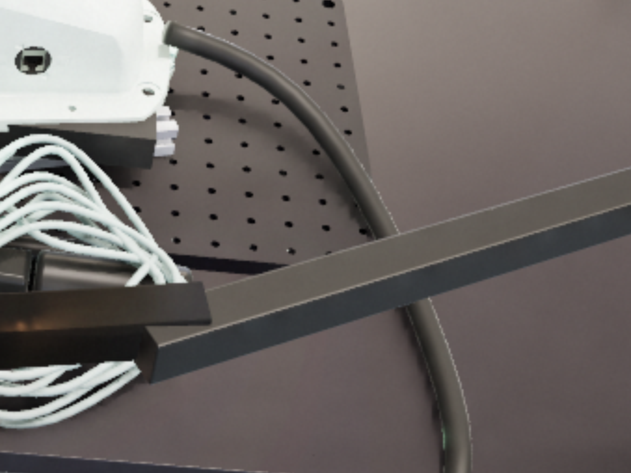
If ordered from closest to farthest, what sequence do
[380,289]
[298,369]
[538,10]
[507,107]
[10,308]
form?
[10,308] → [380,289] → [298,369] → [507,107] → [538,10]

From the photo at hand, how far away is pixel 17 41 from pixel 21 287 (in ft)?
0.520

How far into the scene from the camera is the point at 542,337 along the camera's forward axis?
113.7cm

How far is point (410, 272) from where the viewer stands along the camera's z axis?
2.185 ft

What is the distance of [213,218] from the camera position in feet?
3.737

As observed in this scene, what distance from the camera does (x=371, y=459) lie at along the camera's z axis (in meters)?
1.031

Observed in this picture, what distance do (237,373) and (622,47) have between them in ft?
1.670

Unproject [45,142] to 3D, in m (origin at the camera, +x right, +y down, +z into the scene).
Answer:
(-0.168, -0.059, 1.072)

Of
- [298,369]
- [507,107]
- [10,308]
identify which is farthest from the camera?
[507,107]

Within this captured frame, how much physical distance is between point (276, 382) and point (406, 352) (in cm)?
9.3

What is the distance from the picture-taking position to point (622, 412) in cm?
110.4

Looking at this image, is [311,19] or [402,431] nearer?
[402,431]

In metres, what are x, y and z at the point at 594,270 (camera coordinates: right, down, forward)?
(0.191, 0.023, 1.196)

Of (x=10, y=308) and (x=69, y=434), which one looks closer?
(x=10, y=308)

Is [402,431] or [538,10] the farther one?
[538,10]

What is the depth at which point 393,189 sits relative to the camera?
1213 millimetres

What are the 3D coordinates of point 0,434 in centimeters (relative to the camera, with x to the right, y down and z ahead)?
(-18.0, 11.3, 98.3)

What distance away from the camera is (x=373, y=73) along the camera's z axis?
130.5cm

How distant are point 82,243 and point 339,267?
443mm

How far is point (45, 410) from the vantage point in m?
0.986

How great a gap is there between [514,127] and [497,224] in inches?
23.90

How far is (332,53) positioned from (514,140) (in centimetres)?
15.0

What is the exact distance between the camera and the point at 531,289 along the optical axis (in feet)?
3.835
